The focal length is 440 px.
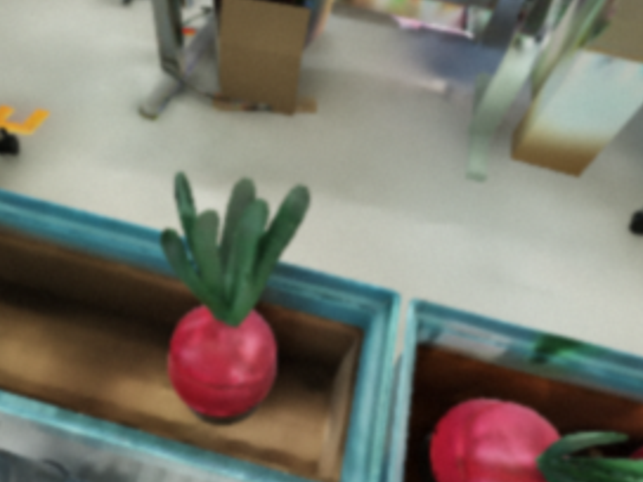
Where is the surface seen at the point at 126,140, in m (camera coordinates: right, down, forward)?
(-0.604, -0.278, 1.321)

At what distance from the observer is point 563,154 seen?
4.933 ft

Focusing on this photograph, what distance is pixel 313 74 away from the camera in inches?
66.81

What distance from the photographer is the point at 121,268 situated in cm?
21.4

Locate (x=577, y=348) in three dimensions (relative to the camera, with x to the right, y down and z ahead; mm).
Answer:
(112, 53, 207)

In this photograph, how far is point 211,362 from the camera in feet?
0.561

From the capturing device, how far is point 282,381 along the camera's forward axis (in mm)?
230

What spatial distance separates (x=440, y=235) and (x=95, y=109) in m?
1.119

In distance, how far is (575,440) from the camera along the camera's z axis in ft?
0.472

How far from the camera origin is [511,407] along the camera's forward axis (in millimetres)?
182

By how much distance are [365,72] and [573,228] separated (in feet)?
2.928

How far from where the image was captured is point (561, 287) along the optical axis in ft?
4.044

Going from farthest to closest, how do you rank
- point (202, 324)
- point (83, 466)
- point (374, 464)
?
point (83, 466) → point (202, 324) → point (374, 464)

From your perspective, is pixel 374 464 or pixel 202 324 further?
pixel 202 324

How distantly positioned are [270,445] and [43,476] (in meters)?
0.138

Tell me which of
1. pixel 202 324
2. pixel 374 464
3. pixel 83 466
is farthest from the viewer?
pixel 83 466

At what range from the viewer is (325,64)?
174.8 cm

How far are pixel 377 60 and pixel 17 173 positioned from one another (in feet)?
4.296

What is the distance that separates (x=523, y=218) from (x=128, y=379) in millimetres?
1351

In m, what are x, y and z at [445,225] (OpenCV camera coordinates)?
(0.330, -0.015, 1.310)

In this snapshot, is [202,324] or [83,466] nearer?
[202,324]

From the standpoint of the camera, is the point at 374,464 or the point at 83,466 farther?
the point at 83,466

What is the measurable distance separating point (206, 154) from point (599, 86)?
1.086 metres
